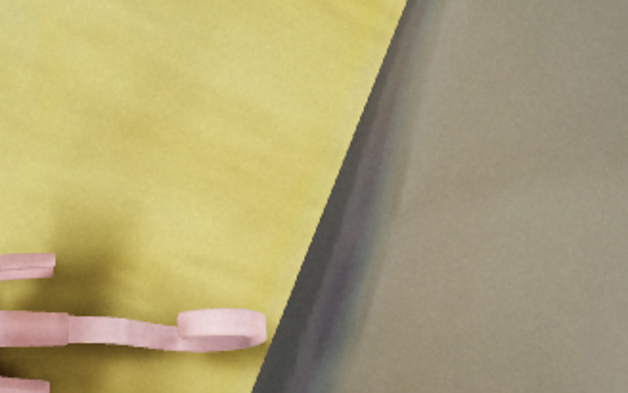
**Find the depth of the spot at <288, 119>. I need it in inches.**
12.9 in

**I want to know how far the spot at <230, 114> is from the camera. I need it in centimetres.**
31.8 cm

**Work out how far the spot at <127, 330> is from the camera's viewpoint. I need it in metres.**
0.264 m

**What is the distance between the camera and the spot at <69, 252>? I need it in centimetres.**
28.3 cm

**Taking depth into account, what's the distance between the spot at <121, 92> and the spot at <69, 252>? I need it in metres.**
0.071 m

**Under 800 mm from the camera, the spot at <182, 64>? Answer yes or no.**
yes

